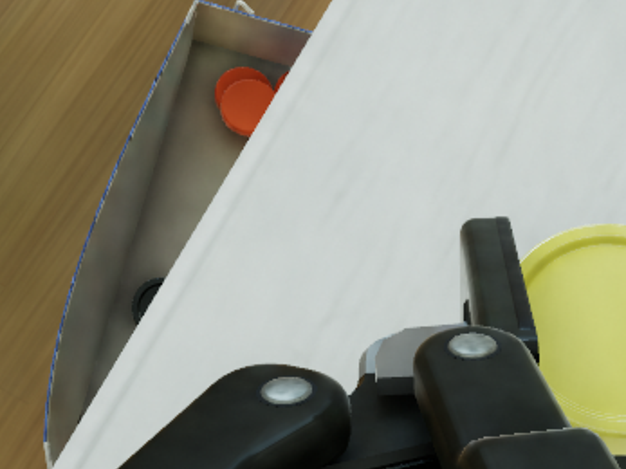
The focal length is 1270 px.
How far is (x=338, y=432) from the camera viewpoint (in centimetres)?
11.9

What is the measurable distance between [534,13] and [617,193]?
0.140 feet

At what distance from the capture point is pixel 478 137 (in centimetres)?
25.6

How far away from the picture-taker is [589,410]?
0.16 m

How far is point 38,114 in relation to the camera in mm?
921

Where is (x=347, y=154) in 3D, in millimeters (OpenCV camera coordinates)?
(7, -16, 251)

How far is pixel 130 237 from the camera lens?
680mm

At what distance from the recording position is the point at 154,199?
0.69 meters

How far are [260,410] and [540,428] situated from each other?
2.6cm

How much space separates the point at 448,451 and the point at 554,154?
0.16 metres

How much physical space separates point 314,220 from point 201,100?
476mm

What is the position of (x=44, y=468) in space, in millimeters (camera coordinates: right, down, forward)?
(-175, 152, 849)

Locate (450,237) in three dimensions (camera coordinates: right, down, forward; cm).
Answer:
(2.7, 0.1, 24.9)

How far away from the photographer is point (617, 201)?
25.6 cm

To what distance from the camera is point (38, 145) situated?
91.4 centimetres

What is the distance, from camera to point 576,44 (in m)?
0.27
